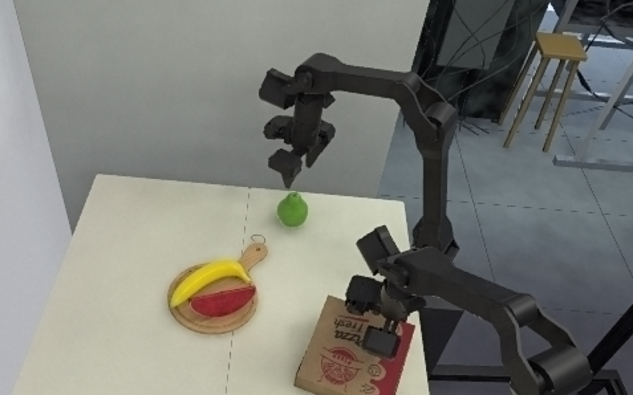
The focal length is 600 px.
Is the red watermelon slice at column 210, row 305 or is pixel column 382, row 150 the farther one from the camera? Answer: Pixel column 382, row 150, by depth.
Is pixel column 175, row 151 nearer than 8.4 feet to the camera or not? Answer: yes
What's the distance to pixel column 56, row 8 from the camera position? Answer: Estimated at 4.9 feet.
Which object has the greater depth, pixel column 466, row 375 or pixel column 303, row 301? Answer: Pixel column 466, row 375 is the more distant one.
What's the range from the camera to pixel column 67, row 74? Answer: Depth: 5.3 feet.
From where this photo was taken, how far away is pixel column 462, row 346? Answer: About 7.2 feet from the camera.
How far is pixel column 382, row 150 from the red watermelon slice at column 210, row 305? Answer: approx 2.8 feet
